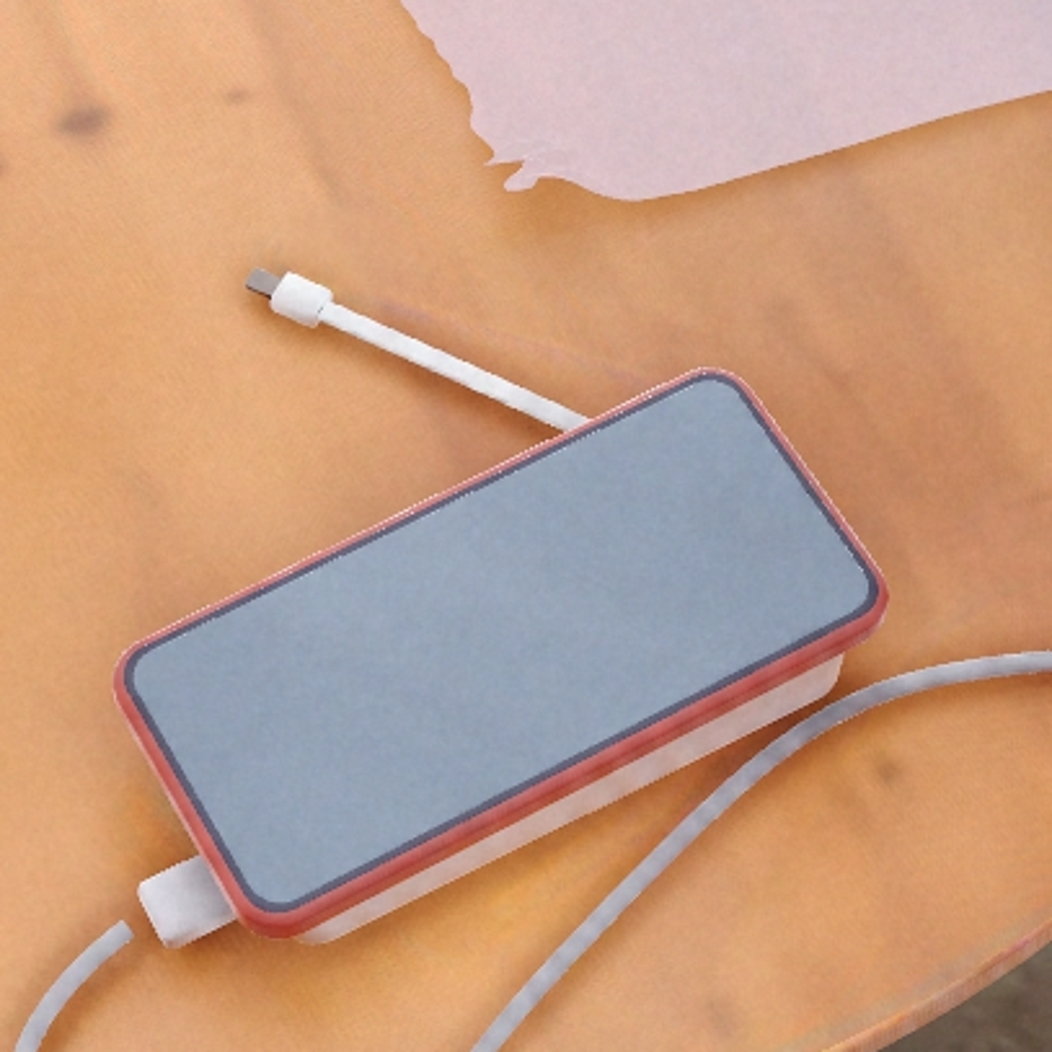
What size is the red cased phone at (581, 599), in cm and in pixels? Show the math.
Physical span ≈ 16.8 cm
Edge pixels: (176, 810), (816, 478)
Span in pixels = sqrt((816 - 176)^2 + (810 - 478)^2) = 721 px
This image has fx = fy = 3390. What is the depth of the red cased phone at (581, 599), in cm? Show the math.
Distance from the camera = focal length * physical span / span in pixels = 3390 * 16.8 / 721 = 79.0 cm
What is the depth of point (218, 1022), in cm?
76.5
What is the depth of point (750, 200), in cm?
87.8
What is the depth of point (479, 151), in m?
0.885
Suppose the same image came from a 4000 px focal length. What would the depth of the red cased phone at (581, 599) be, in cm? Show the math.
Distance from the camera = focal length * physical span / span in pixels = 4000 * 16.8 / 721 = 93.2 cm
